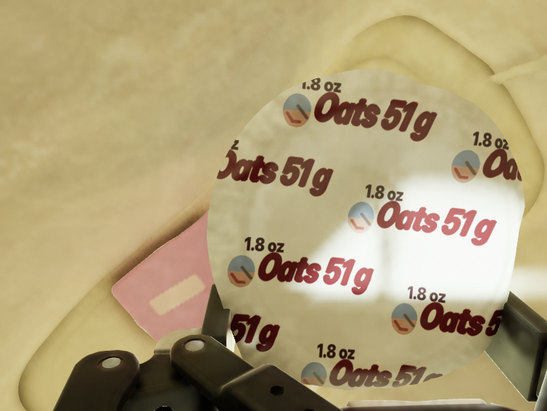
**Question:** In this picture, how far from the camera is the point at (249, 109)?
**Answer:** ~18.7 centimeters.

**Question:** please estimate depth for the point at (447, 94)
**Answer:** ~13.1 centimeters.

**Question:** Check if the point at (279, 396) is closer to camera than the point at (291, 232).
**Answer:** Yes.

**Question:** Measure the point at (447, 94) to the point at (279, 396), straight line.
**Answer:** ~9.6 centimeters.

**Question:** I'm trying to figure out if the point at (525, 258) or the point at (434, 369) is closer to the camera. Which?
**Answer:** The point at (434, 369).

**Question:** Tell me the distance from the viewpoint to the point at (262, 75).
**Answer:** ~17.1 centimeters.

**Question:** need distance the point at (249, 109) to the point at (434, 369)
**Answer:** ~11.9 centimeters.

